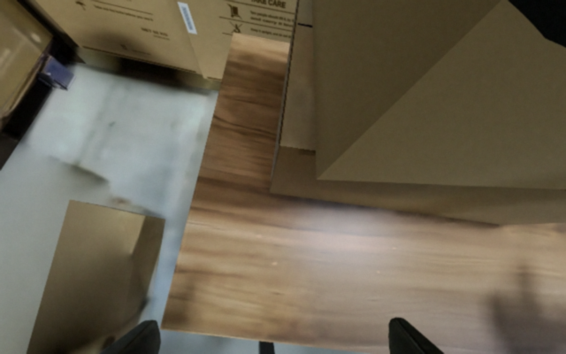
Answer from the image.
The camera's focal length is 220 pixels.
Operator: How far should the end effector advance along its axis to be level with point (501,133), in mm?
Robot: Looks like 37 millimeters.
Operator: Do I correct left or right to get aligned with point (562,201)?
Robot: That's right.
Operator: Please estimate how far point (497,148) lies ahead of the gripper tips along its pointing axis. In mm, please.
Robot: Around 51 millimeters to go.
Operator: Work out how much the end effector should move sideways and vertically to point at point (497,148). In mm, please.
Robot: That's 120 millimeters to the right and 65 millimeters up.
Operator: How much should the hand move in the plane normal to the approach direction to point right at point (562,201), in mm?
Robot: In the end effector's frame, pointing the fingers straight at point (562,201) calls for a shift of 323 millimeters to the right and 16 millimeters down.
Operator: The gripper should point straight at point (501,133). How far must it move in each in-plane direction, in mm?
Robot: About 105 millimeters to the right and 75 millimeters up.
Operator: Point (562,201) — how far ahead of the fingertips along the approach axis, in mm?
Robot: Roughly 163 millimeters ahead of the tips.
